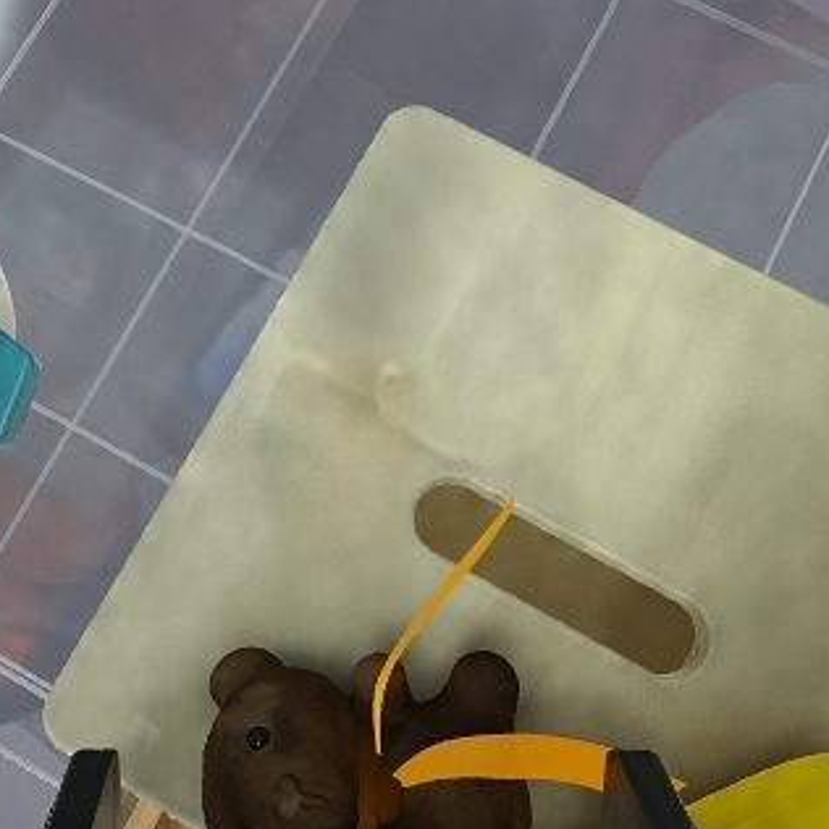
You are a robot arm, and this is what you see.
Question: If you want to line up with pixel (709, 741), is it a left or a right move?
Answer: right

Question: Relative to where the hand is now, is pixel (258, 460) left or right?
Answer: left

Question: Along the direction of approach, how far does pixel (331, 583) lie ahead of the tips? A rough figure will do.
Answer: roughly 3 centimetres

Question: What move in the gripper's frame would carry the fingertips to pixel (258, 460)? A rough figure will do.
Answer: left 2 centimetres, up 4 centimetres, forward 4 centimetres

